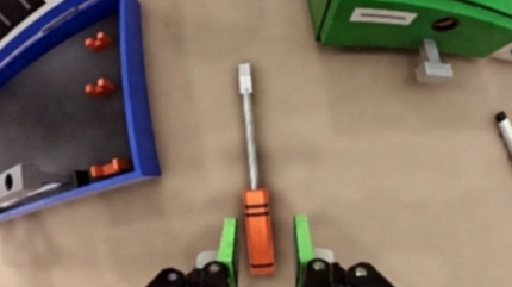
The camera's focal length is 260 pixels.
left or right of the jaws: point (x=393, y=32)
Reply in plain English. Confirmed: right.
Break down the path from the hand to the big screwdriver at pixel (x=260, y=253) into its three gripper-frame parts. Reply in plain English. Shift 0.4 centimetres to the left, 3.7 centimetres down and 2.0 centimetres forward.
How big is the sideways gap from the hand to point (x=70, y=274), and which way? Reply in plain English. That's 20.9 centimetres to the left.
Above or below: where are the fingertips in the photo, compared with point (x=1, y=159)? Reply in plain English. The fingertips appear below point (x=1, y=159) in the photo.
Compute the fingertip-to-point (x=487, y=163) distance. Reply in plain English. Point (x=487, y=163) is 23.2 centimetres away.
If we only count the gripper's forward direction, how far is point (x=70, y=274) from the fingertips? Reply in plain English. 1.9 centimetres in the pointing direction.
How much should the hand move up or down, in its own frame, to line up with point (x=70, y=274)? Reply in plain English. Roughly 9.2 centimetres down.
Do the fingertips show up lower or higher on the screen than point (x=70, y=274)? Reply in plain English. The fingertips are higher in the image.
